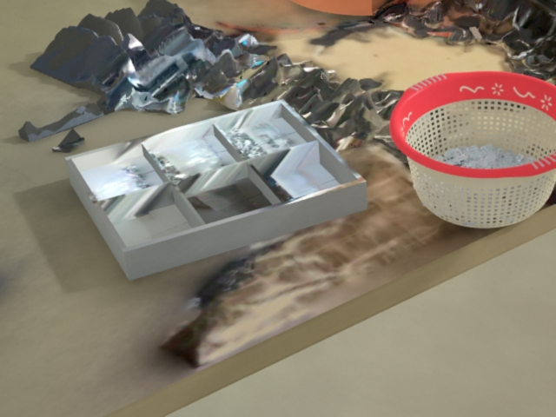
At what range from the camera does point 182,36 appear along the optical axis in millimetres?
1161

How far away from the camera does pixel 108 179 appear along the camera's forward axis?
97.8cm

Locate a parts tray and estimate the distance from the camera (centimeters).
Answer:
[301, 214], 91.3 centimeters

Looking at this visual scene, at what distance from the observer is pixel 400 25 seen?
1.192 metres

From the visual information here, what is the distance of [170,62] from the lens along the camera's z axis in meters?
1.118

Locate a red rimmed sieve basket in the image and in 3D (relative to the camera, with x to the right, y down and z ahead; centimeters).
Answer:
(457, 82), at (15.8, -11.0, 95.8)

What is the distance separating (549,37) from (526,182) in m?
0.309

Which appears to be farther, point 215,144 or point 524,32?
point 524,32

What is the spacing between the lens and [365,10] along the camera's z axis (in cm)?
121.8

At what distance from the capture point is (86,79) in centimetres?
114.0

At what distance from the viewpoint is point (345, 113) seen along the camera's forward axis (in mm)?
1032

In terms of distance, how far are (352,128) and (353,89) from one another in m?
0.051

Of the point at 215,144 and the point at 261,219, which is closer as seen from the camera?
the point at 261,219

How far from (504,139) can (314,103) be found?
0.189 m

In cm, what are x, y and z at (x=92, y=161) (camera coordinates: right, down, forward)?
(-16.9, -4.3, 99.1)

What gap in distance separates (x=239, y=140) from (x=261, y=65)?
0.454 ft

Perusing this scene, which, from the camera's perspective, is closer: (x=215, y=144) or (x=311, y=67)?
(x=215, y=144)

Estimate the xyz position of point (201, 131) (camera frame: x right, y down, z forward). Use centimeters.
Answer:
(-7.2, -7.2, 101.7)

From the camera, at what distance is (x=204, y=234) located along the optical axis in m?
0.888
